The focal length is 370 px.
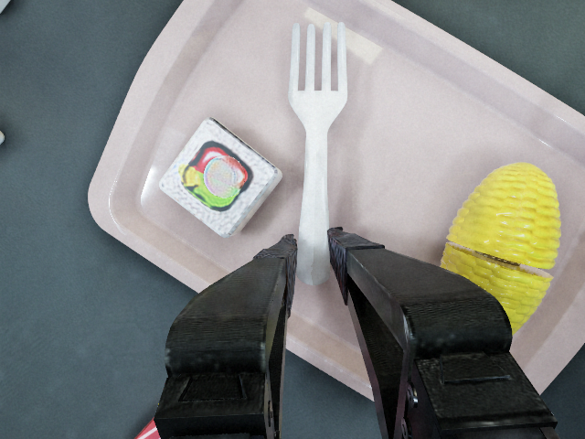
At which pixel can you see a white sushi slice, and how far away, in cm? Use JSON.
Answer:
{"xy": [228, 172], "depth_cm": 15.2}

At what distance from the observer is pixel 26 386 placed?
189mm

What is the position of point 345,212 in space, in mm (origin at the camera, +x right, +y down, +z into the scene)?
(24, -3, 172)

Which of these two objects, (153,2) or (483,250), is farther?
(153,2)

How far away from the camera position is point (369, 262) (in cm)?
10.6

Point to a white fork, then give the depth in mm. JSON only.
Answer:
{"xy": [312, 251], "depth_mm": 148}

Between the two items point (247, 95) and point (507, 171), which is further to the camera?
point (247, 95)

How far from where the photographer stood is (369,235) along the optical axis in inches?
6.75

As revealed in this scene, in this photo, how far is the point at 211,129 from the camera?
15.1 centimetres

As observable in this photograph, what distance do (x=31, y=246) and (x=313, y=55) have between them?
16.4cm

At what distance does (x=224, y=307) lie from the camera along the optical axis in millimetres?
83

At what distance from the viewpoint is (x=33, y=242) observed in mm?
184

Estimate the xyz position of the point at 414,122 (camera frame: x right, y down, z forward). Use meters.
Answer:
(0.055, -0.044, 0.167)

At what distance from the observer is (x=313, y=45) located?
14.2 centimetres

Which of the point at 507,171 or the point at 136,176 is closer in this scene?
the point at 507,171

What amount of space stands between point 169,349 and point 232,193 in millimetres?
87

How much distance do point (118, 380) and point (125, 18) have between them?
17.7cm

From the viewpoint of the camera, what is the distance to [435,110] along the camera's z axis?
0.167 metres

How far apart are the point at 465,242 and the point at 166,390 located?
0.380 ft
